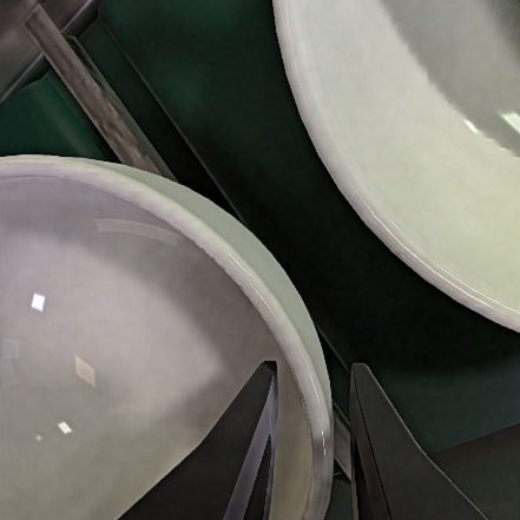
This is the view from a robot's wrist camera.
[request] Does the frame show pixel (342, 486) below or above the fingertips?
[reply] Below.
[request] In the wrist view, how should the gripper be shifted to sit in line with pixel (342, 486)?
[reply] Right: 0.4 inches and down: 2.8 inches.
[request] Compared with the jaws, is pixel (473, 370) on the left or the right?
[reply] Right.
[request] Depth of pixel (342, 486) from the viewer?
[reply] 6.3 inches.
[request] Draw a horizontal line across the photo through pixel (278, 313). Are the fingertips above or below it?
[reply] Below.
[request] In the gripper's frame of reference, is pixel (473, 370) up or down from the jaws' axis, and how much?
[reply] Down: 0.6 inches.
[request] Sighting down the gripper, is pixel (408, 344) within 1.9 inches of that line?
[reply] Yep.
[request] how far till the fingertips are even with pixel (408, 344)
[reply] 1.0 inches.
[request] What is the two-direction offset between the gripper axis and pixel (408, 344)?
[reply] Right: 1.0 inches and down: 0.4 inches.
